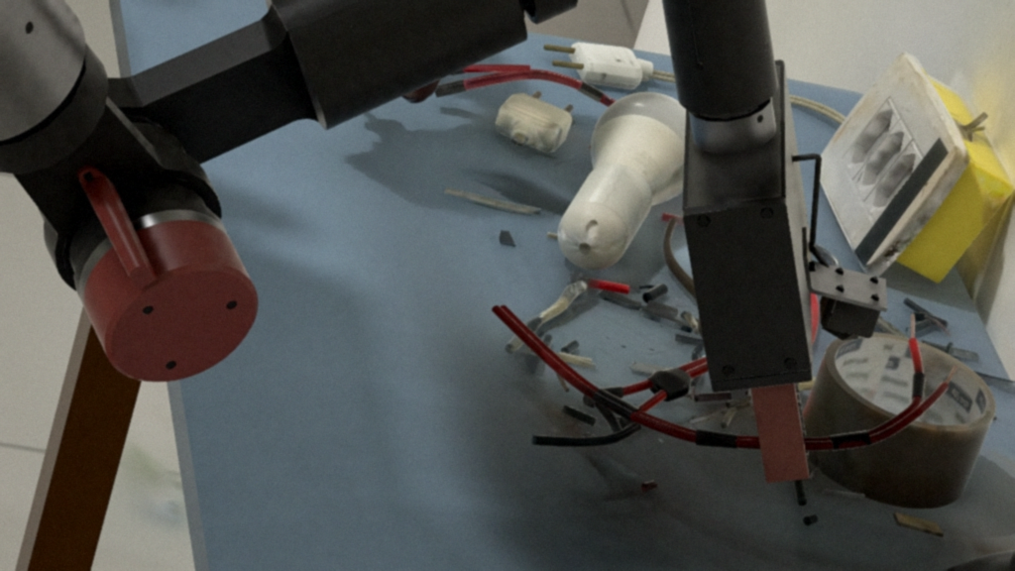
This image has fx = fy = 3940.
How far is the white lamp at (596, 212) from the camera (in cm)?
197.0
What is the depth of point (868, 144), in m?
2.128
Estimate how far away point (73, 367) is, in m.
2.218
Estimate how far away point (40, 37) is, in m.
1.428
